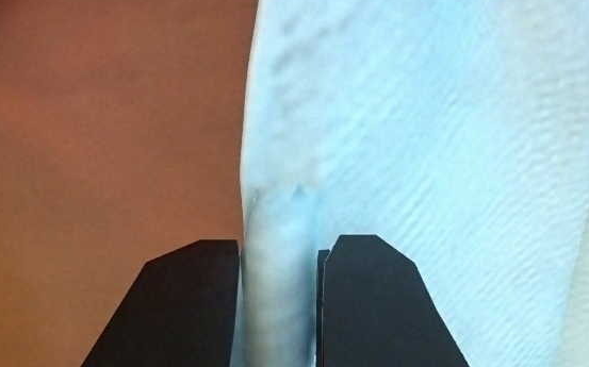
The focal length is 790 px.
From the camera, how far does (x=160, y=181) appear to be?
176 millimetres

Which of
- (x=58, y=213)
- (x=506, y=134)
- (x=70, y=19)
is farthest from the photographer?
(x=58, y=213)

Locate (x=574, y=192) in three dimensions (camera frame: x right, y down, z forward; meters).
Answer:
(0.053, 0.002, 0.149)

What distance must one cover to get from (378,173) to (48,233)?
0.10 metres

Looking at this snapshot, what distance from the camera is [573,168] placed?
14.5 centimetres

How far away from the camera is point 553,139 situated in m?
0.14

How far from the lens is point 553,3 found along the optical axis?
125mm

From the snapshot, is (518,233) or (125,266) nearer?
(518,233)

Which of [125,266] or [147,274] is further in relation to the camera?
[125,266]

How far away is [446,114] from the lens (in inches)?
4.89

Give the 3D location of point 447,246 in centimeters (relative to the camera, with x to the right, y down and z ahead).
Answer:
(2.7, 1.1, 13.8)

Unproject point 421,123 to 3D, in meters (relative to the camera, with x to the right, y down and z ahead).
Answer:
(0.019, -0.009, 0.119)

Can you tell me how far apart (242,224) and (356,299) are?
92 millimetres

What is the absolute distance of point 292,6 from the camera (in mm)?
98

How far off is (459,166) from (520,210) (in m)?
0.02

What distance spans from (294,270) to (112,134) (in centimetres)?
8.8

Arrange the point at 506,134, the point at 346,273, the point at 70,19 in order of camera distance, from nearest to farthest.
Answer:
the point at 346,273 < the point at 506,134 < the point at 70,19

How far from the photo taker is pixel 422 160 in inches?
4.85

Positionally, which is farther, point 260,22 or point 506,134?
point 506,134

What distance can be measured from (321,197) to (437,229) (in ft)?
0.12

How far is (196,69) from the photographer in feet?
0.53

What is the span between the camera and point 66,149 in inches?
6.95
